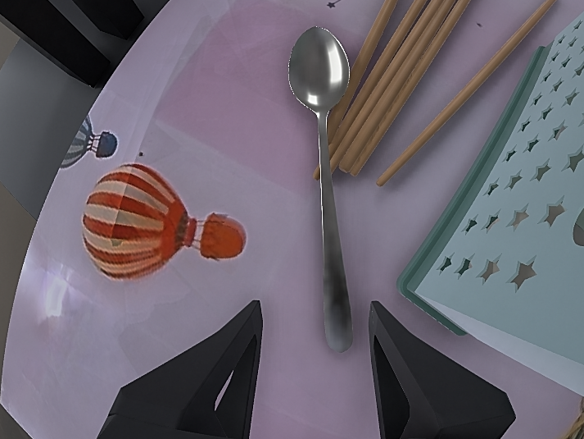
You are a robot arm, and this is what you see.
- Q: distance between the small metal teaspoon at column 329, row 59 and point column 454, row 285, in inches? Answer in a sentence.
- I'd say 4.9 inches.
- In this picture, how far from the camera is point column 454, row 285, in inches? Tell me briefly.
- Roughly 3.8 inches from the viewpoint.
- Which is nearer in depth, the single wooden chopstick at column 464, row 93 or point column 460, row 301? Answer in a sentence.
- Pretty sure it's point column 460, row 301.
